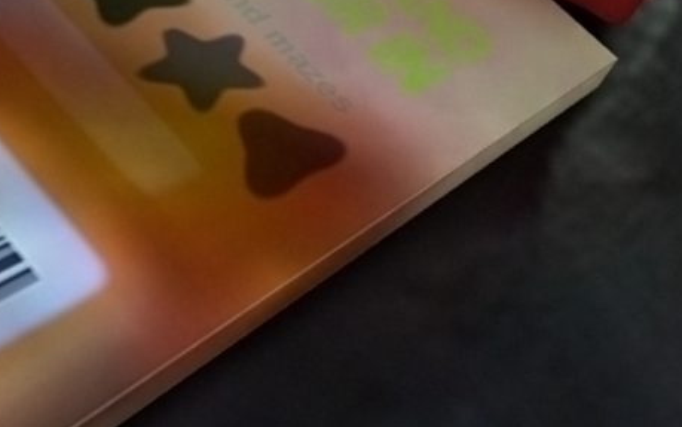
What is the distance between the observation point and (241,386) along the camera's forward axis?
14.6 centimetres

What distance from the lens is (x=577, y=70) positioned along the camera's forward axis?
20.1 centimetres

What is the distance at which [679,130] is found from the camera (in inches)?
8.62

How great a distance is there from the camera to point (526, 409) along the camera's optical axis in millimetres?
155

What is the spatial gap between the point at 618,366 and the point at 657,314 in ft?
0.069

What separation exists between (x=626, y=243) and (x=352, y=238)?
0.265 ft

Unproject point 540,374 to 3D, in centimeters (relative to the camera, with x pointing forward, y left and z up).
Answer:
(16.0, -4.5, -3.6)

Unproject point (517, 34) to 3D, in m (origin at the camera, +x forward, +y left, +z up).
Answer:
(0.204, -0.051, 0.051)

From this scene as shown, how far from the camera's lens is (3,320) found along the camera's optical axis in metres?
0.131

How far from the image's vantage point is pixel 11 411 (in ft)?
0.404

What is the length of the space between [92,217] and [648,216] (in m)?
0.139

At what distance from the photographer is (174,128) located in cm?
15.9

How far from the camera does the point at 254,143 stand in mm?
161

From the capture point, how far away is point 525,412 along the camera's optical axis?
0.154m

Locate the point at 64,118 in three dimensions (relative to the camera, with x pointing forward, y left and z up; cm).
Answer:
(15.5, 5.2, 1.9)

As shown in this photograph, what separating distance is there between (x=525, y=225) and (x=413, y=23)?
0.062 m
